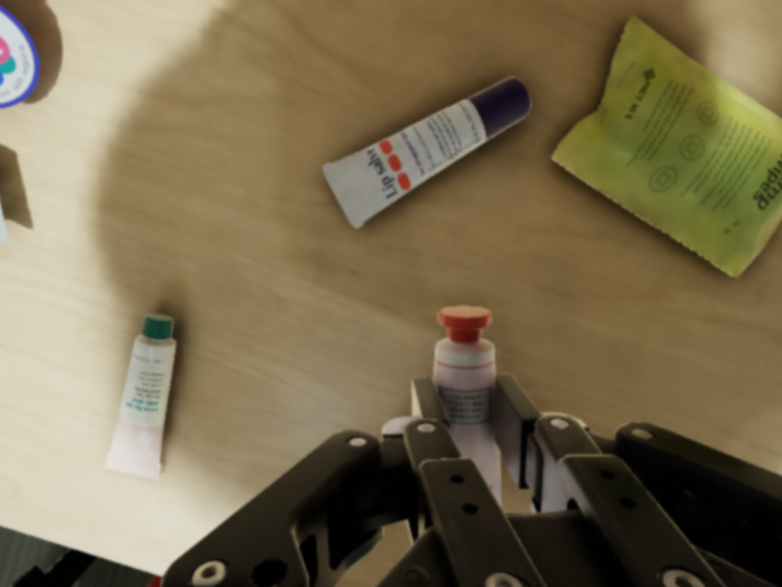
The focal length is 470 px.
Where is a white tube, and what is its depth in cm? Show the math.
Position in the image: (361, 177)
Endpoints: (336, 198), (483, 125)
Span in the image = √((483 - 336)² + (198 - 125)²) = 164 px
True span ≈ 6.3 cm
Depth = focal length · true span / span in the image = 470 · 6.3 / 164 = 18.1 cm
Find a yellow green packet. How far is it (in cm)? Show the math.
Position in the image: (636, 152)
Endpoints: (604, 95), (781, 218)
Span in the image = √((781 - 604)² + (218 - 95)²) = 216 px
True span ≈ 8.7 cm
Depth = focal length · true span / span in the image = 470 · 8.7 / 216 = 18.9 cm
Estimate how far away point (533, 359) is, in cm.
20.7
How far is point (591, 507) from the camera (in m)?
0.09
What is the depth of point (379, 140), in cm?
19.5
